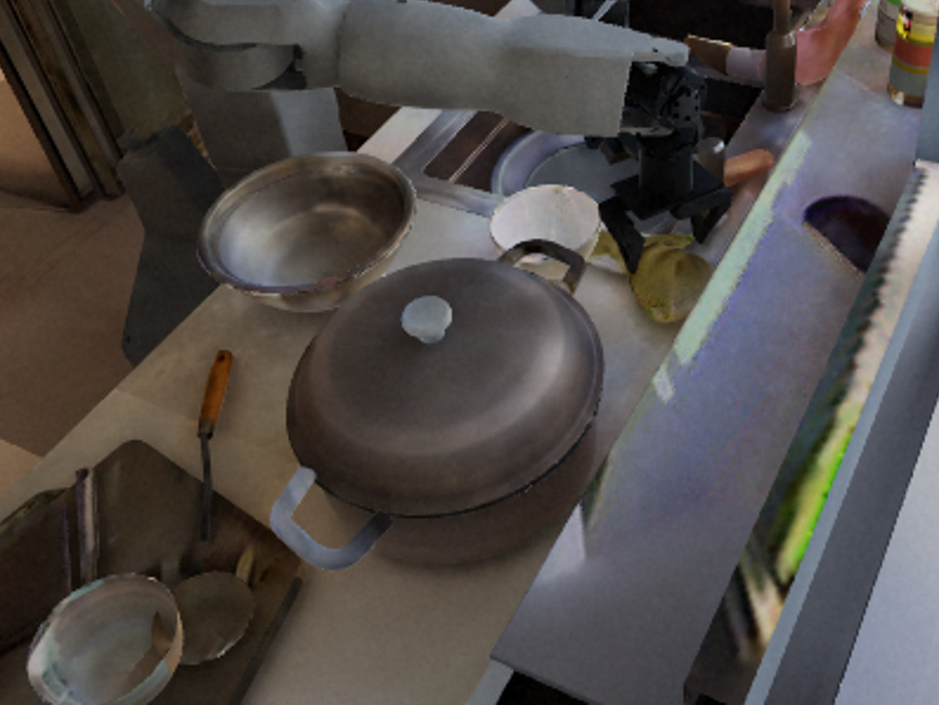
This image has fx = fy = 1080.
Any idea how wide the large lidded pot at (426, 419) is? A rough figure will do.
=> Around 11 inches
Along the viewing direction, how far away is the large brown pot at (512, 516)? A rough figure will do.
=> Around 39 inches
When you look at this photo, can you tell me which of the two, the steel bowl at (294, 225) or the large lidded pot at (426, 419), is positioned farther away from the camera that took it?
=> The steel bowl
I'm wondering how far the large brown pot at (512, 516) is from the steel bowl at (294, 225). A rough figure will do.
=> Around 23 inches
